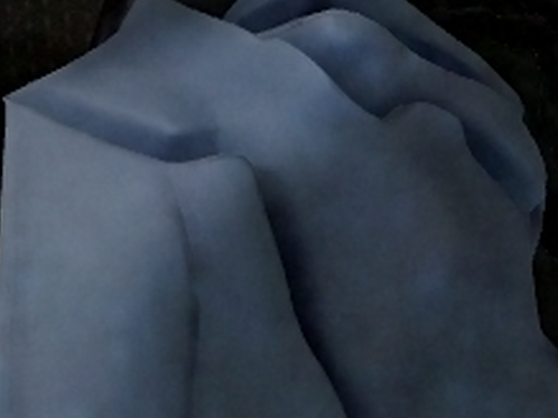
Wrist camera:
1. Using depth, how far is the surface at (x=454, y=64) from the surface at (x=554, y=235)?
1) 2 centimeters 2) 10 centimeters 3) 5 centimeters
2) 10 centimeters
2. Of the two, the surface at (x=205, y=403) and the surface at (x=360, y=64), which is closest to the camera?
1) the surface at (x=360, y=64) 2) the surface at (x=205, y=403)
2) the surface at (x=205, y=403)
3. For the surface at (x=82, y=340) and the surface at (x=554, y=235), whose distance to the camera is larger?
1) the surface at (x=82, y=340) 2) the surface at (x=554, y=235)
2) the surface at (x=554, y=235)
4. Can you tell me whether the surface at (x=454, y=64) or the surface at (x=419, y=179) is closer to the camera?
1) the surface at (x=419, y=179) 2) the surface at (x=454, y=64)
1) the surface at (x=419, y=179)
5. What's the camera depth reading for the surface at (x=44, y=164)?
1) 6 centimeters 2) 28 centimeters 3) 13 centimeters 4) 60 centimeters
3) 13 centimeters
